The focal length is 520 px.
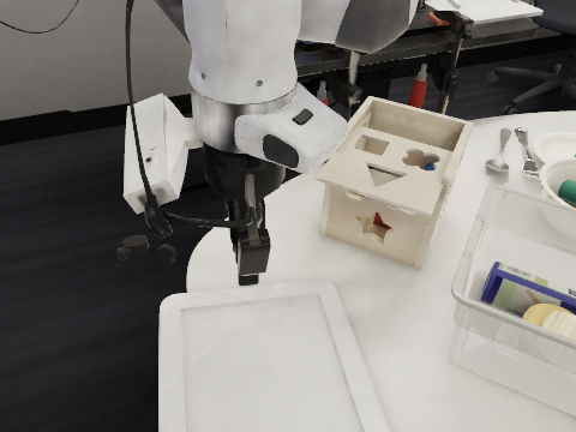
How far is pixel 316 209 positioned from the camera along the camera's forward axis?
0.728 metres

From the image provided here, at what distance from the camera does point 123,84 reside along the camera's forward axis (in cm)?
218.2

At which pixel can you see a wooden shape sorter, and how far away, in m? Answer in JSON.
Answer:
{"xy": [414, 217], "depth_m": 0.606}

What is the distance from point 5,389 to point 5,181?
0.925 m

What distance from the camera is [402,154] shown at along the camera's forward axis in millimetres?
606

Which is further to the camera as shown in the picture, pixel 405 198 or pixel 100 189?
pixel 100 189

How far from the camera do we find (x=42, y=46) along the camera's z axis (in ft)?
6.406

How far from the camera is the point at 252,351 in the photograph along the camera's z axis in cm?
53.5

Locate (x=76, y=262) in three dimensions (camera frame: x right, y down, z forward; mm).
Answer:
(-678, 148, 1638)

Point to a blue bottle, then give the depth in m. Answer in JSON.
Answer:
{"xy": [521, 288], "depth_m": 0.568}

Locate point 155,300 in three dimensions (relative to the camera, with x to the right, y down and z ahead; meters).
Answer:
(-0.398, 0.254, 1.539)

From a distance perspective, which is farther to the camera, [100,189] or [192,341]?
[100,189]

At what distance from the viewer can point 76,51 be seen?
2017 mm

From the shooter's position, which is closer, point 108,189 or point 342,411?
point 342,411

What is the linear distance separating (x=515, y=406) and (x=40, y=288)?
4.661 feet

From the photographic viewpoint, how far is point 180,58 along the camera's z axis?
2.222 m

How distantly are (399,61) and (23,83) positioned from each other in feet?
5.454

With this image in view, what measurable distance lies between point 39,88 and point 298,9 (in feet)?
6.504

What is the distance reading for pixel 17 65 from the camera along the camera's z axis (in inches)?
76.97
